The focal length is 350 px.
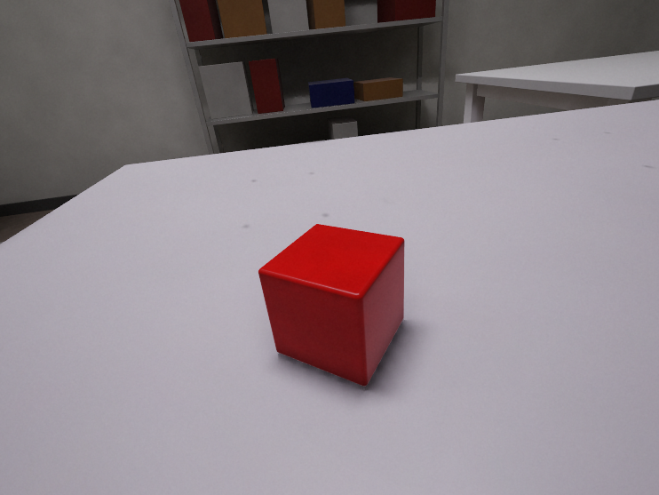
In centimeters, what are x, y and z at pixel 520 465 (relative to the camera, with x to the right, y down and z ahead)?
(5.2, 5.9, 9.5)

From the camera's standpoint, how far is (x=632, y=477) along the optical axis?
0.090 meters

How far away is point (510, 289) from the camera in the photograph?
6.33 inches

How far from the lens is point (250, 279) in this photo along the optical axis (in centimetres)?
18.9

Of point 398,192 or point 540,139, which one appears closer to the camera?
point 398,192

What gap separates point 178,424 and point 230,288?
3.05 inches

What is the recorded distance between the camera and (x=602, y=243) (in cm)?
18.7

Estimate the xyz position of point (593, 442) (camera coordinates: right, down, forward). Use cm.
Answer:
(7.5, 5.5, 9.8)

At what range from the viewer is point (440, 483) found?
0.093 m

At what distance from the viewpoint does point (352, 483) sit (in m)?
0.095

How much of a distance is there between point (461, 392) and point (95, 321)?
6.63 inches

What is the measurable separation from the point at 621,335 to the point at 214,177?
0.354m

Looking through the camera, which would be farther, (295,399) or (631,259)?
(631,259)

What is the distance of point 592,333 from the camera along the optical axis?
0.436 ft

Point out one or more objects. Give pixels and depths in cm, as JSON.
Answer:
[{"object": "red cube", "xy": [341, 335], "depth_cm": 11.3}]

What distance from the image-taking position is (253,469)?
0.101 meters

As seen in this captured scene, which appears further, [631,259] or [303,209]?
[303,209]

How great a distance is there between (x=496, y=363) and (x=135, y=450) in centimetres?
12.5
